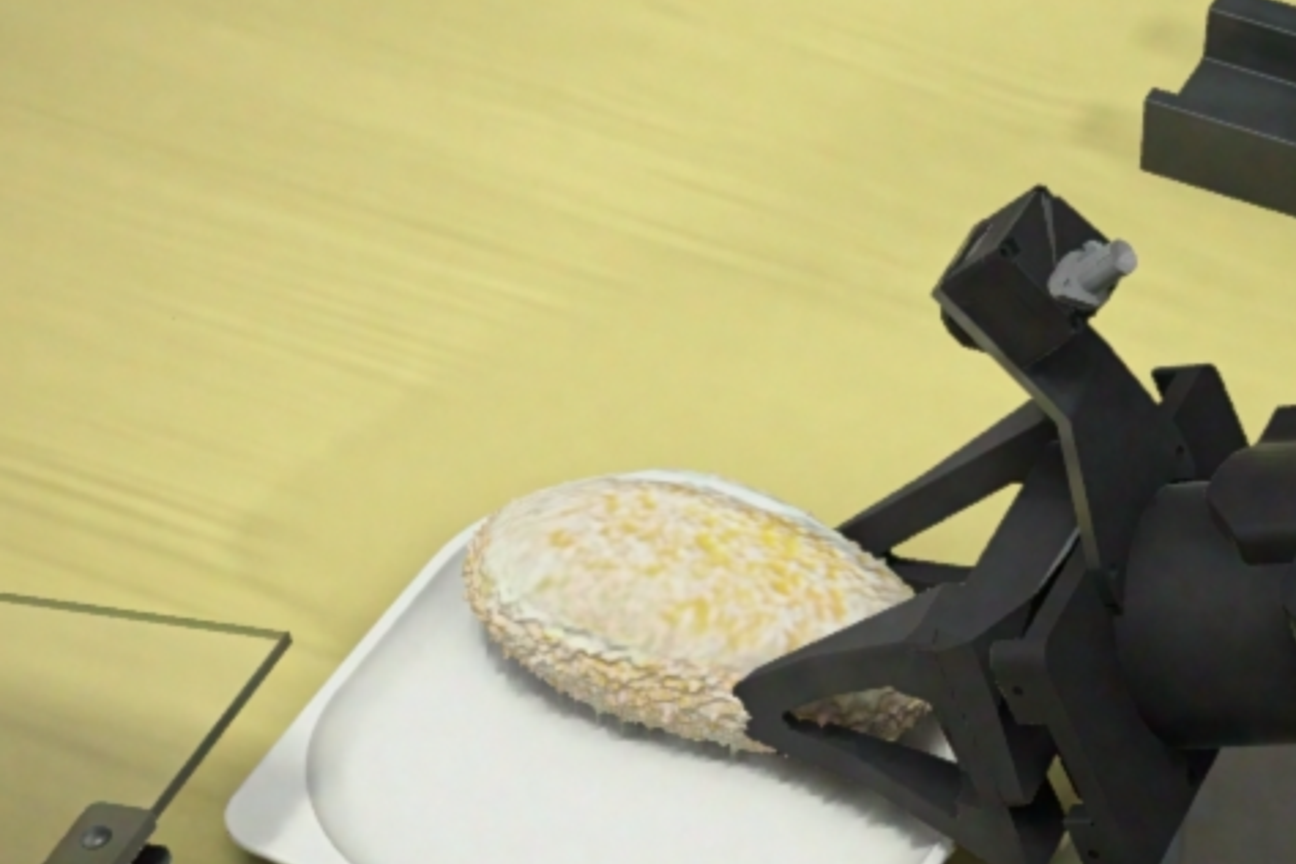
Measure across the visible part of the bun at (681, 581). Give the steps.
Physical span: about 6.0 cm
Edge pixels: (607, 713), (739, 481)
Span in pixels = sqrt((739 - 607)^2 + (713 - 481)^2) = 267 px
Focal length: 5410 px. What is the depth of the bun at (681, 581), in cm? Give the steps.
Distance = focal length * physical span / span in pixels = 5410 * 6.0 / 267 = 121.6 cm
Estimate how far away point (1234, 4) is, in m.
1.382
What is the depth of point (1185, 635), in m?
1.126
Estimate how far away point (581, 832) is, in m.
1.193
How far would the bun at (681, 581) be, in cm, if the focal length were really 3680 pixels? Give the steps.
Distance = focal length * physical span / span in pixels = 3680 * 6.0 / 267 = 82.7 cm
